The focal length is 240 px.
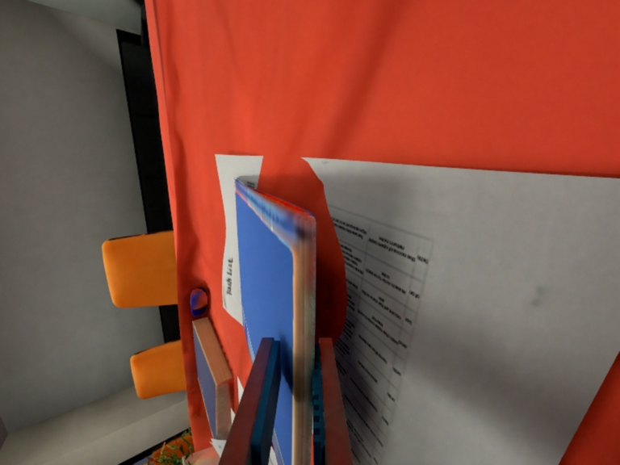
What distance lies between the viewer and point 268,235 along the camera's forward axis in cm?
11.9

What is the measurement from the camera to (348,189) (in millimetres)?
130

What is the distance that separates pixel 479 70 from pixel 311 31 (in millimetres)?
100

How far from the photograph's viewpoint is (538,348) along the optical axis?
70 millimetres

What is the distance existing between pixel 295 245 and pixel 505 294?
69mm

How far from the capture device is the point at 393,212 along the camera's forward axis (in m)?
0.107

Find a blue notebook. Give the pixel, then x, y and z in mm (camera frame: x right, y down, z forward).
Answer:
[217,413], at (-174, 341, 450)

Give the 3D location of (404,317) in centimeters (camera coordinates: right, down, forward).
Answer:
(4.3, 3.9, 10.9)

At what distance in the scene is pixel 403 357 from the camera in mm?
112

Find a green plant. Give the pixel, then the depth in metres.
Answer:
[203, 457], 0.558 metres

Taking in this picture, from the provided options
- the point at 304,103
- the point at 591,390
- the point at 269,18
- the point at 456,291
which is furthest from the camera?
the point at 269,18

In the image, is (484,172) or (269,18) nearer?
(484,172)

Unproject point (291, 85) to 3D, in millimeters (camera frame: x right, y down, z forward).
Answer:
(-12, -94, 153)

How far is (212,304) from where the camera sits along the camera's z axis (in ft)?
1.750

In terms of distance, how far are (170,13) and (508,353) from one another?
0.664 meters

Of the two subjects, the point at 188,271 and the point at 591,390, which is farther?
the point at 188,271

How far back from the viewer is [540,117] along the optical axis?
6.5cm

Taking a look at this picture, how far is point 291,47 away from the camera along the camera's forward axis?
0.145 m

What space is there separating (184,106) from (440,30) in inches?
20.05
